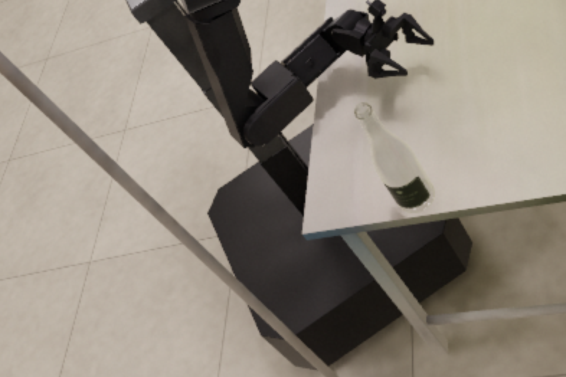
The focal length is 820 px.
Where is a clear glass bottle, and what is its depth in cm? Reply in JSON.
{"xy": [418, 187], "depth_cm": 151.5}
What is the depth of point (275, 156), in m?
2.042
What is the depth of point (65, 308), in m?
2.823
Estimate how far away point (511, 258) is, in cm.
224.9
